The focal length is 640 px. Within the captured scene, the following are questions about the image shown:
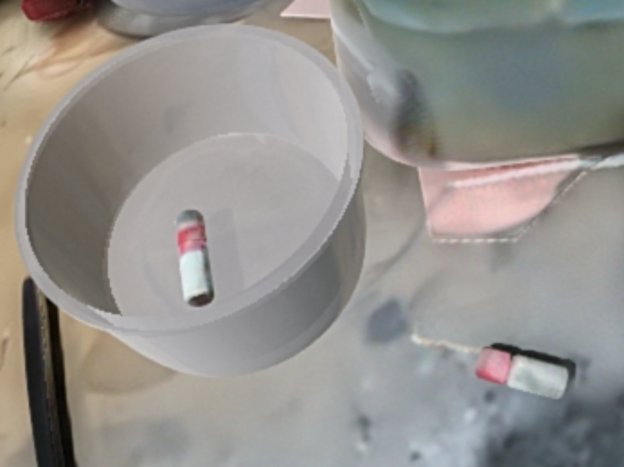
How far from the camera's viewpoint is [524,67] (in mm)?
138

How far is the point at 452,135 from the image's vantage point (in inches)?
6.31

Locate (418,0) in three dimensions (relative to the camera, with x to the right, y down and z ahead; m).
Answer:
(0.021, -0.049, 0.126)

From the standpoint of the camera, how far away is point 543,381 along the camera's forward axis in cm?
14.1

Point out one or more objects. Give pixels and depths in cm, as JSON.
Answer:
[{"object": "slim black stick", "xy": [45, 419], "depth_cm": 16.6}, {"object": "light grey bowl", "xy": [103, 261], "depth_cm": 18.8}]

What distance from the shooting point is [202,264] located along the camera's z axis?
0.563 ft

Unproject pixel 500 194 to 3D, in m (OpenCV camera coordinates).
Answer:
(0.054, -0.012, 0.177)

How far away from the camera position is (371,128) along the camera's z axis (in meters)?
0.17

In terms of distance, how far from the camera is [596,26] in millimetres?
126

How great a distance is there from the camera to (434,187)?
183mm

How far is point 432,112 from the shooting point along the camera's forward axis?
15.4 cm
